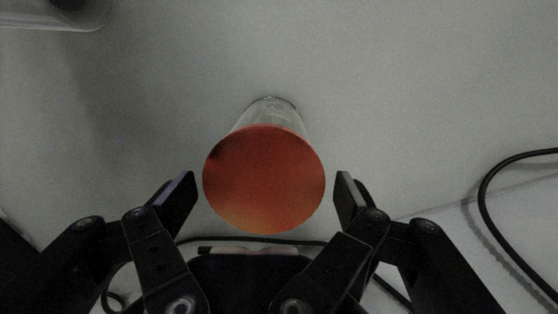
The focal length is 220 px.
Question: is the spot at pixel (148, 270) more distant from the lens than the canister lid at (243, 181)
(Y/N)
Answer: N

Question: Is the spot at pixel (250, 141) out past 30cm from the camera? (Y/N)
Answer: N

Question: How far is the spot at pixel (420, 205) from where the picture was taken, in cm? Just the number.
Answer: 30.0

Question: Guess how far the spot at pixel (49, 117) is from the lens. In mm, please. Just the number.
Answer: 256

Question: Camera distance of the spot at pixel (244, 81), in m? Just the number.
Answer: 0.239

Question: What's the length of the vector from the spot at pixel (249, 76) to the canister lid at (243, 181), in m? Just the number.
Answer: 0.145

